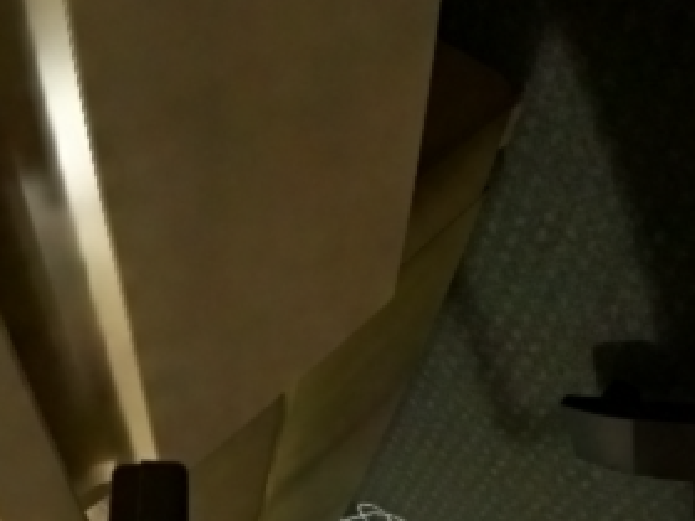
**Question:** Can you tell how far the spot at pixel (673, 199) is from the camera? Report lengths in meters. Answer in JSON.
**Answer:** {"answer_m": 0.574}

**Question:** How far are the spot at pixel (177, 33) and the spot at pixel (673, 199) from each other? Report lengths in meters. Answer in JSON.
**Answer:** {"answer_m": 0.564}

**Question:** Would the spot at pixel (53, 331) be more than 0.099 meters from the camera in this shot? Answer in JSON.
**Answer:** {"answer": true}

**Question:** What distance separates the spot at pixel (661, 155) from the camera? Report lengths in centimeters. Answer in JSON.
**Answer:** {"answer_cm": 56.1}

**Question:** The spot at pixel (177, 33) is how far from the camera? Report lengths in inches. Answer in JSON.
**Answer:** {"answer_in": 3.9}

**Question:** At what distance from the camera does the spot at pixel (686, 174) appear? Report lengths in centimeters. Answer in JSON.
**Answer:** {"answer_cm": 55.4}

